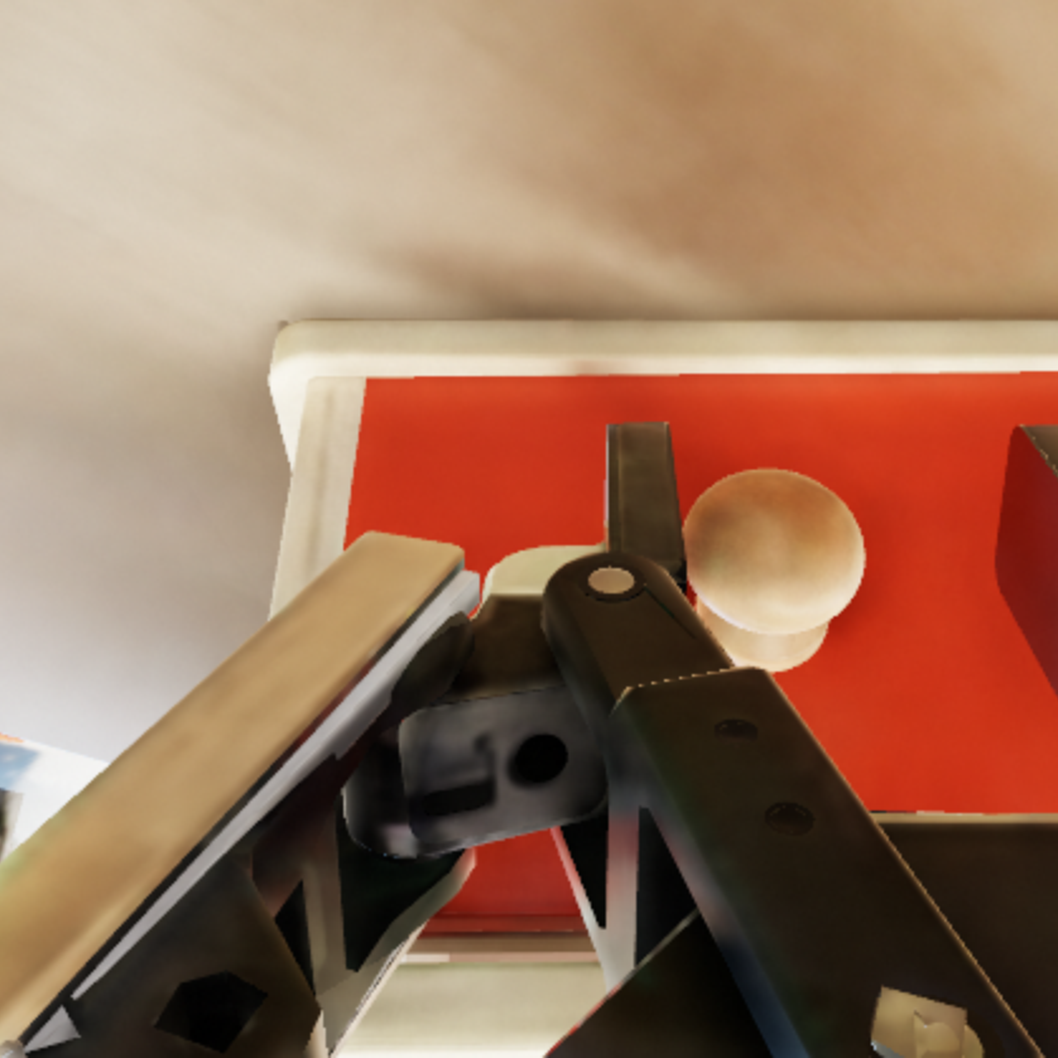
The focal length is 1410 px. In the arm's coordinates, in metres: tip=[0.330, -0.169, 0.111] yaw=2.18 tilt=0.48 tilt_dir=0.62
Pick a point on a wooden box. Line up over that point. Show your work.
Wooden box: at (326, 430)
Spot straight below the gripper: (791, 200)
Error right in the picture ≈ -0.069 m
Error up in the picture ≈ -0.027 m
Picture right, in the arm's axes = (cos(yaw), sin(yaw)) = (cos(2.18), sin(2.18)) = (-0.572, 0.820)
Picture up, in the arm's axes = (-sin(yaw), cos(yaw)) = (-0.820, -0.572)
Move = error right · picture right + error up · picture up = -0.069 · (-0.572, 0.820) + (-0.027) · (-0.820, -0.572) = (0.062, -0.041) m
New position = tip + move = (0.330, -0.169) + (0.062, -0.041) = (0.392, -0.210) m
Distance to move = √(0.062² + (-0.041)²) = 0.074 m
Lined up before the move (within 0.02 m)? 0.074 ≥ 0.02, so no
